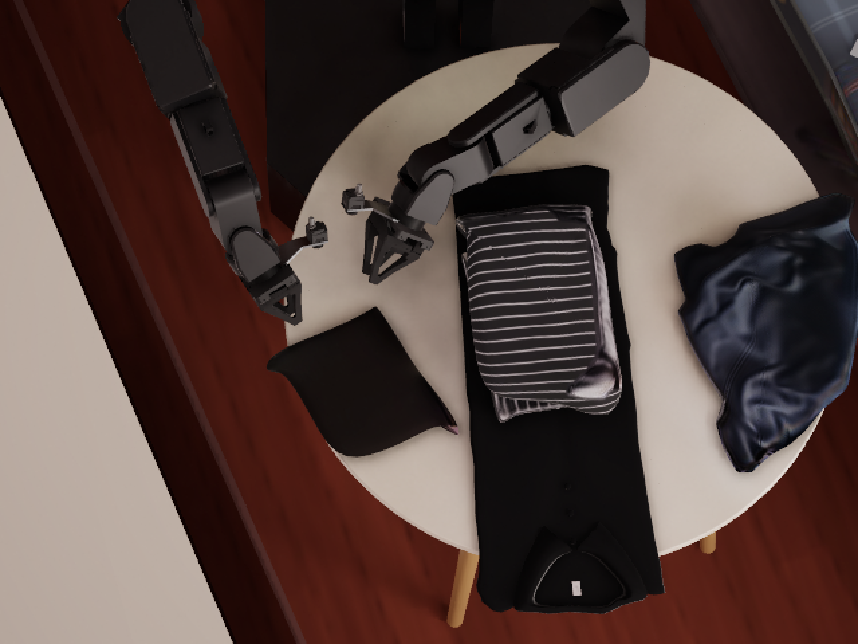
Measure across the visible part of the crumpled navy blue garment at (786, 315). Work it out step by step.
Physical span ≈ 30.8 cm
Endpoints: (754, 220), (819, 413)
Span in the image = √((819 − 754)² + (413 − 220)²) = 204 px
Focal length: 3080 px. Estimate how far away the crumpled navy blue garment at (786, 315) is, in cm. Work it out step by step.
Distance = focal length × physical span / span in the image = 3080 × 30.8 / 204 = 465.0 cm
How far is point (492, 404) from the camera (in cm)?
436.9
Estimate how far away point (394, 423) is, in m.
4.344
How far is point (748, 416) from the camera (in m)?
4.360
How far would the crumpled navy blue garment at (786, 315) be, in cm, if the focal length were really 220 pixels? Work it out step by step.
Distance = focal length × physical span / span in the image = 220 × 30.8 / 204 = 33.2 cm
